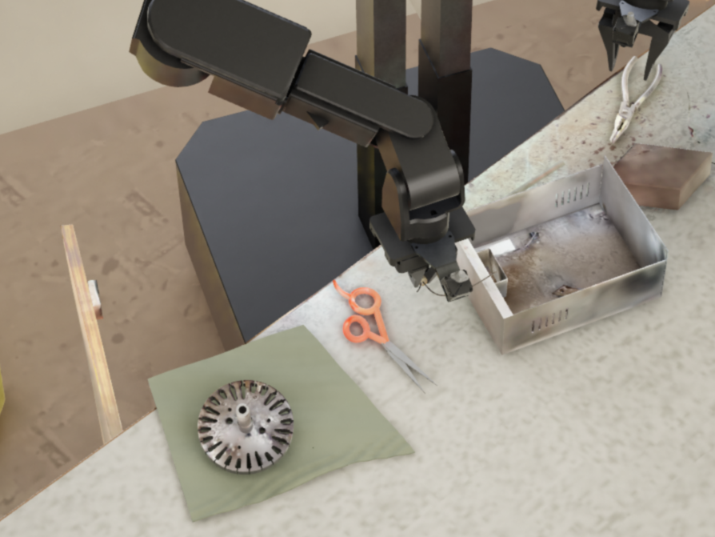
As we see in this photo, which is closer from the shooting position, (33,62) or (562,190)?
(562,190)

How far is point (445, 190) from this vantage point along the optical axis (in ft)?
7.814

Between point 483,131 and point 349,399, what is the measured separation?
102.9 centimetres

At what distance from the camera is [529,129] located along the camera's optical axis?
3507 millimetres

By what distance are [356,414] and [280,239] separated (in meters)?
0.860

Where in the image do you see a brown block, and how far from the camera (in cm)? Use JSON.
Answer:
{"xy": [643, 174], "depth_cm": 272.0}

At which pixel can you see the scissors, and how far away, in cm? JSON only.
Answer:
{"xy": [401, 360], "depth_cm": 259.6}

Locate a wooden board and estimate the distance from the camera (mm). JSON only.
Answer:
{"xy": [97, 357], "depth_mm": 2660}

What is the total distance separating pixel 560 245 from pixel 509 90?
2.932ft

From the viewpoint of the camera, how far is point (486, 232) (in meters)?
2.692

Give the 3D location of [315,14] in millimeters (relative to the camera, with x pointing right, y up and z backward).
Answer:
(-75, 454, -4021)

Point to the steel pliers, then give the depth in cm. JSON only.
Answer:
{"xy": [624, 108], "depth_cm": 282.4}

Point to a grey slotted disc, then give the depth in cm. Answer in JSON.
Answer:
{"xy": [247, 440], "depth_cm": 250.3}

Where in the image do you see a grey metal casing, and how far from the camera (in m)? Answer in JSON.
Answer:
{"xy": [613, 238], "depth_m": 2.706}

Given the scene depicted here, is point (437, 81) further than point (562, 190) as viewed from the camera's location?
Yes

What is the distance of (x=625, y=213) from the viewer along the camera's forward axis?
2.670 metres

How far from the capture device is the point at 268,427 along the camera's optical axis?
250.8 cm

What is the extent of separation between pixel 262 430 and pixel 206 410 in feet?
0.231

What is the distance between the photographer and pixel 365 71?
3104 millimetres

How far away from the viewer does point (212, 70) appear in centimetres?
232.6

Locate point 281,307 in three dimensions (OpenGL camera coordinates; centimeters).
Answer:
(-11.2, -5.7, -329.9)

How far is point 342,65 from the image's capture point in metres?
2.376

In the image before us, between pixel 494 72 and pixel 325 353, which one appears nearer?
pixel 325 353
